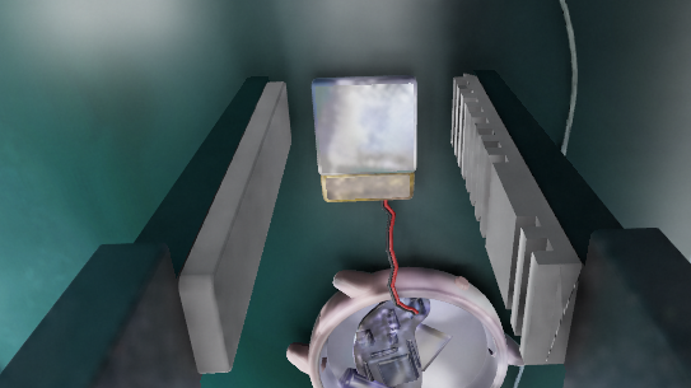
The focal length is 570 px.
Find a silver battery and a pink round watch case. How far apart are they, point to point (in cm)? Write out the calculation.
Silver battery: pixel (351, 116), depth ≈ 10.2 cm
Pink round watch case: pixel (456, 321), depth ≈ 12.4 cm
Offset across the image ≈ 4.7 cm
Depth offset = 12.4 - 10.2 = 2.2 cm
Straight-line distance = √(offset across the image² + depth offset²) = √(4.7² + 2.2²) = 5.2 cm
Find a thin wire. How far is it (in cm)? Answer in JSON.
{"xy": [565, 13], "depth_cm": 9.6}
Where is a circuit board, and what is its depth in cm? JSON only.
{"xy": [392, 351], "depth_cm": 12.5}
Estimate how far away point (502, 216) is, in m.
0.06
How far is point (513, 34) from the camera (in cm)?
10.0
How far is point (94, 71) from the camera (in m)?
0.10
